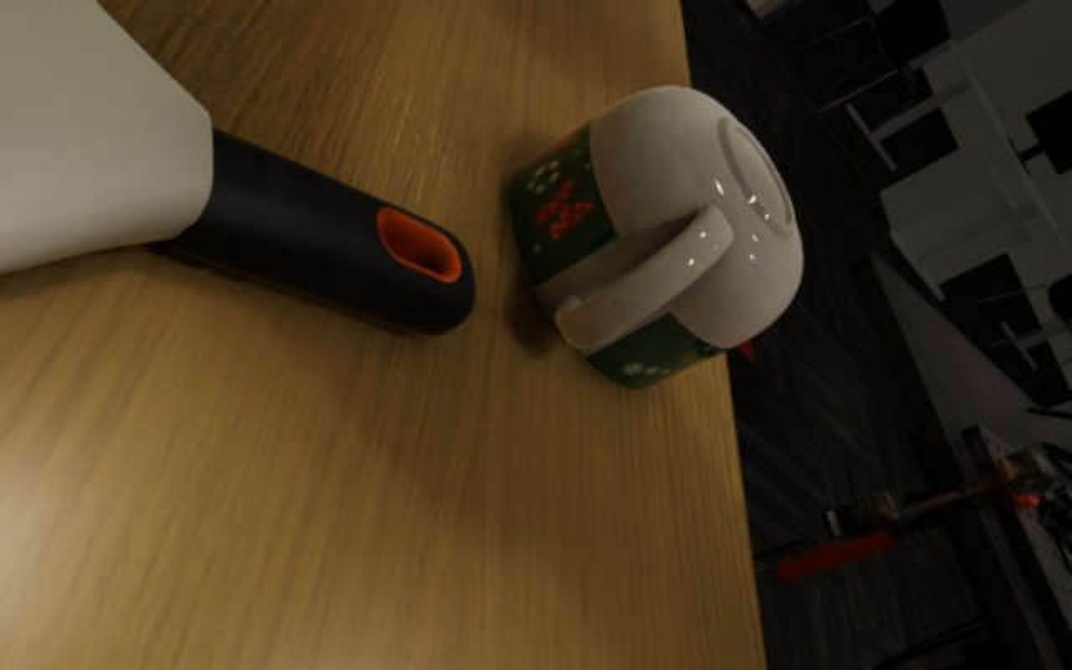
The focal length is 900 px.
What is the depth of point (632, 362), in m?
0.372
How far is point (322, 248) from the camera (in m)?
0.242
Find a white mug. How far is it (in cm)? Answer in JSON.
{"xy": [677, 255], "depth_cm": 31.2}
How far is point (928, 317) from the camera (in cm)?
74.0
